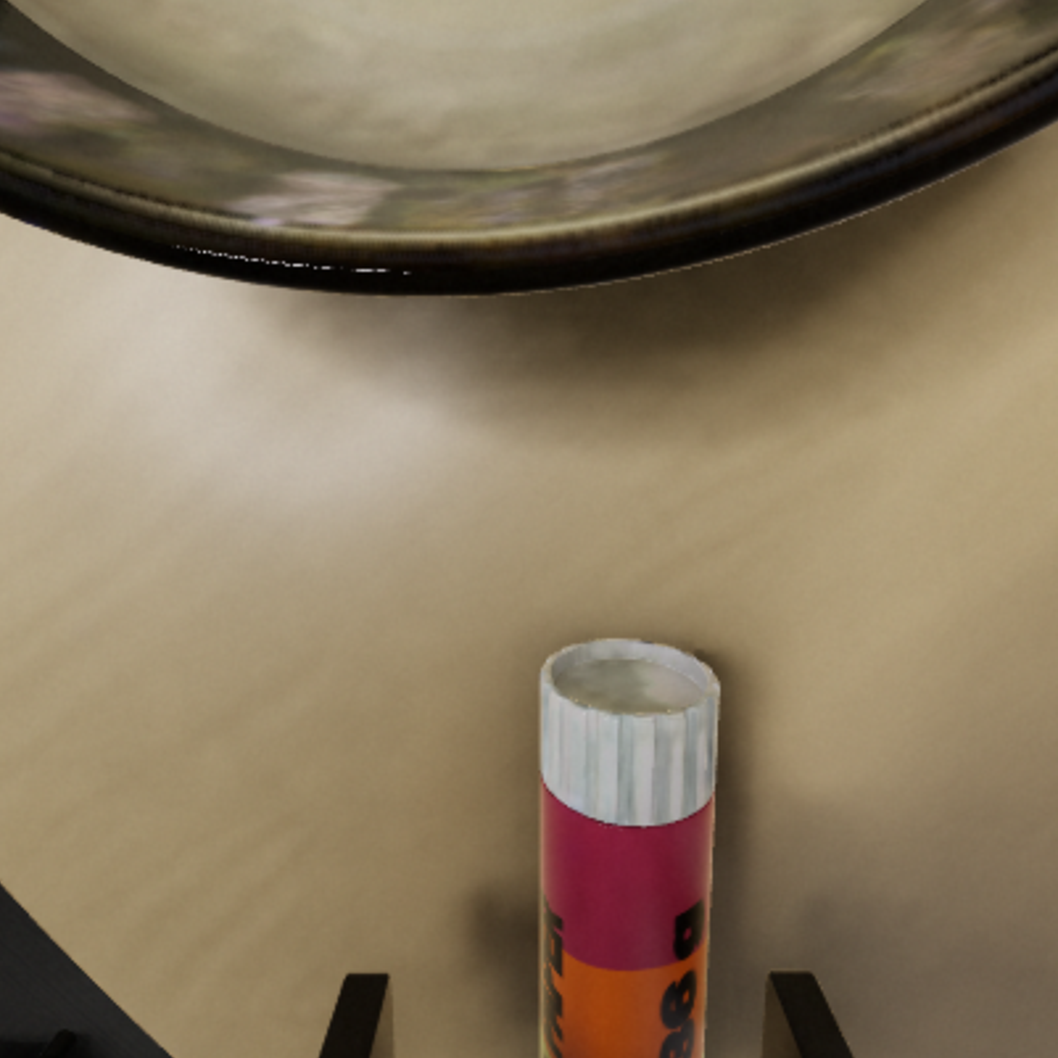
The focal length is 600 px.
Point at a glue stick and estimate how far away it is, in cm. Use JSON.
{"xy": [647, 787], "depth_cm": 8.6}
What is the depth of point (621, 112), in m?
0.074
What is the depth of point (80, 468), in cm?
11.2
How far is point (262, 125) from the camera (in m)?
0.072
